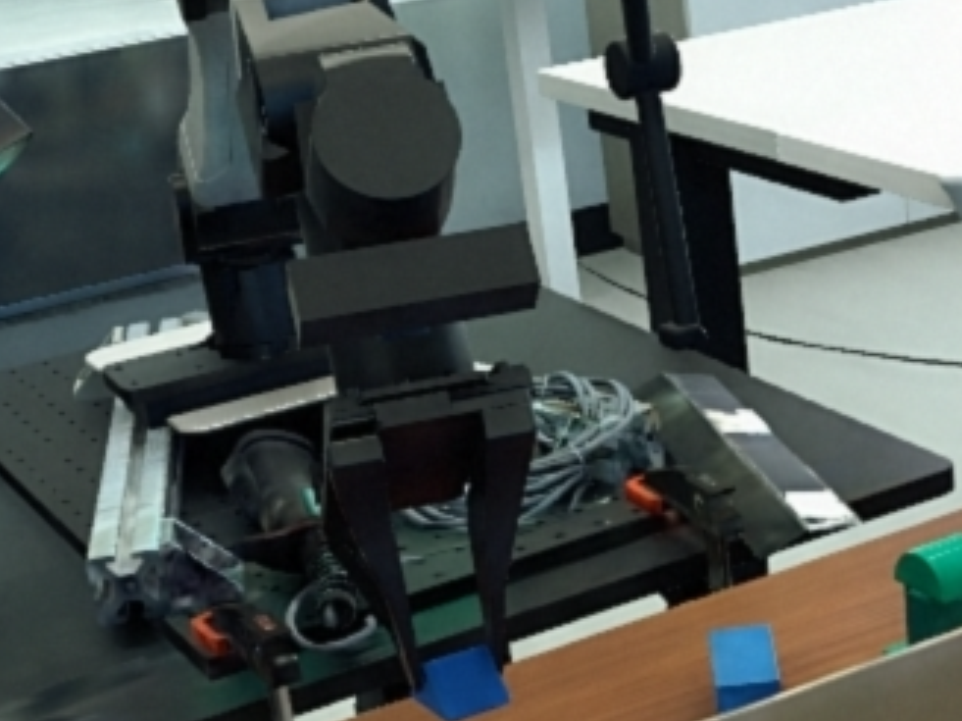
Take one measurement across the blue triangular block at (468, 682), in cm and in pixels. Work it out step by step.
True size ~ 3.7 cm
Edge pixels: (416, 700), (499, 672)
Apparent size = sqrt((499 - 416)**2 + (700 - 672)**2) = 88 px
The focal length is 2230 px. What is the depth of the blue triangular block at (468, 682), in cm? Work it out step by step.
Depth = focal length * true size / apparent size = 2230 * 3.7 / 88 = 93.8 cm
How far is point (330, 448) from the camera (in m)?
0.844
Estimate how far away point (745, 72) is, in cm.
205.1
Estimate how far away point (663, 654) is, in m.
1.091
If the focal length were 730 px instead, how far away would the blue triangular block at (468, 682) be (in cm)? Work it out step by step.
Depth = focal length * true size / apparent size = 730 * 3.7 / 88 = 30.7 cm
